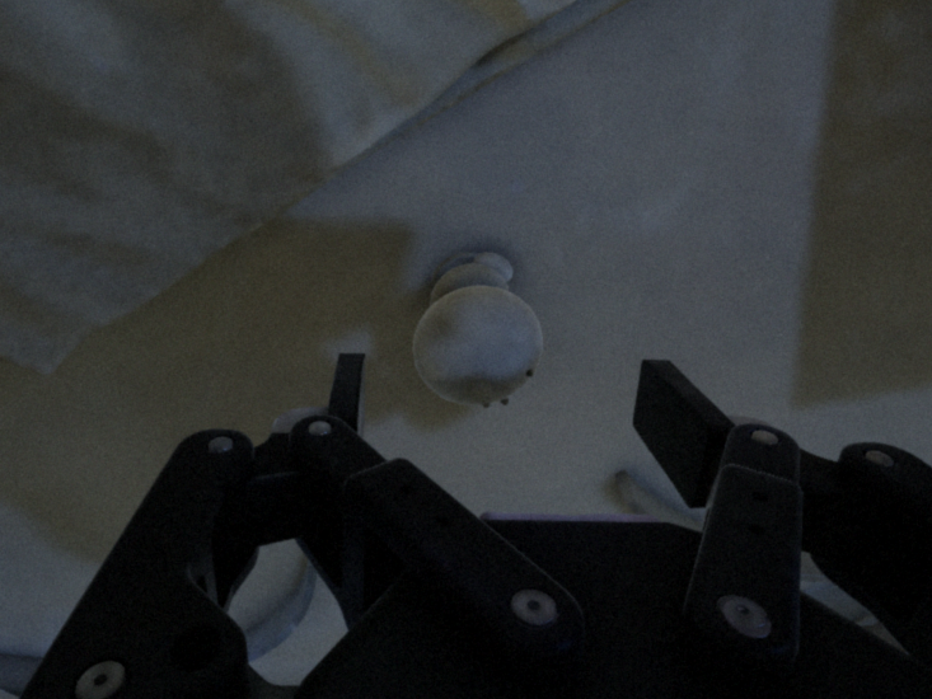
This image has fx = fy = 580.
I want to know how far point column 717, row 98 is from the camera. (in cm) Round it.
Answer:
21 cm.
Does the TCP fall short of point column 919, row 43 after 3.5 cm along its heading? True or false?
Answer:
True.
How far to go forward till I'm level with point column 499, row 215 in cm? Round it.
Answer:
8 cm.
Tell me whether the hand should shift up or down, as the wrist camera sees it, to point at point column 717, row 98.
Answer:
Up.
Before grasping point column 499, row 215, what lateral and vertical alignment move is needed in cm? Round it.
Answer:
Right 1 cm, up 3 cm.
How much higher or lower than the tool line is point column 919, row 43, as seen by the wrist camera in cm? Round it.
Answer:
Up 10 cm.
Quick one: lateral offset from the jaws to point column 717, row 98 in cm? Round it.
Answer:
Right 9 cm.
